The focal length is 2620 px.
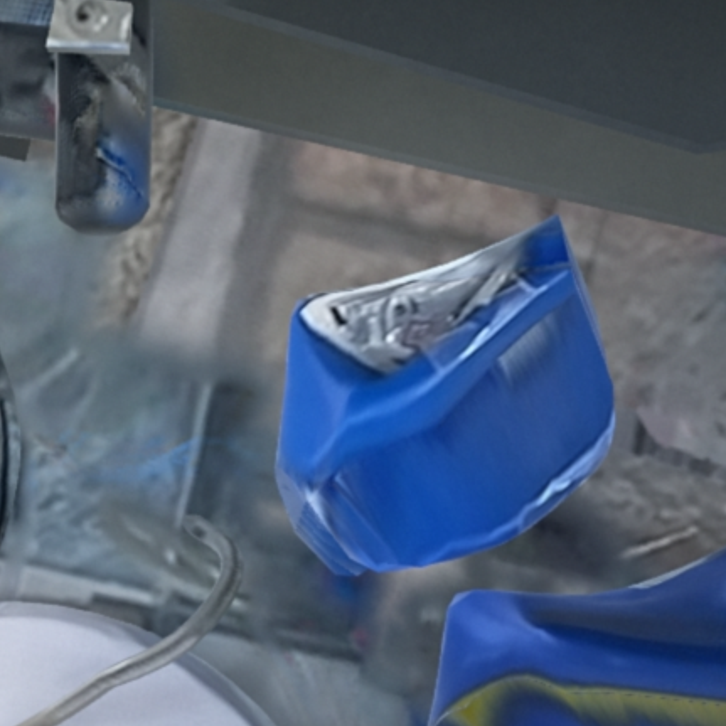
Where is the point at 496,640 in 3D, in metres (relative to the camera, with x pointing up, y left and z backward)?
(-0.097, -0.046, -0.923)

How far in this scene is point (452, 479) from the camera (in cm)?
95.4

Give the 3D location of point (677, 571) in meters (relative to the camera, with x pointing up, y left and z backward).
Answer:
(-0.079, -0.119, -1.000)

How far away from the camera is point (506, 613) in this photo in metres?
0.933

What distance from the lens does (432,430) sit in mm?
936

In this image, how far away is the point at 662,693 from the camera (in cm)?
91.7

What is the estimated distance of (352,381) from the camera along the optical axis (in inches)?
37.40

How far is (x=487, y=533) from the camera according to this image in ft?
3.218

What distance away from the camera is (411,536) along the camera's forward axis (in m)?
0.967

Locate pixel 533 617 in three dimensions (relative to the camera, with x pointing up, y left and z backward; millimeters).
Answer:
(-89, -60, -928)

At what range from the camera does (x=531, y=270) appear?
95.3cm

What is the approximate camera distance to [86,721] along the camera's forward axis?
45.28 inches
